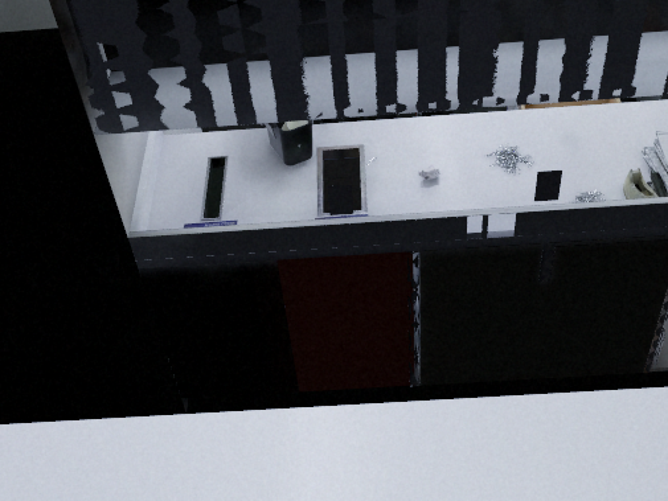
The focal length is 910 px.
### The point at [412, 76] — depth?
2.55 meters

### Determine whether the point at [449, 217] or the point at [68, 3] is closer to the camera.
the point at [68, 3]

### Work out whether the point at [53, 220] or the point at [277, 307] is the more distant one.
the point at [53, 220]

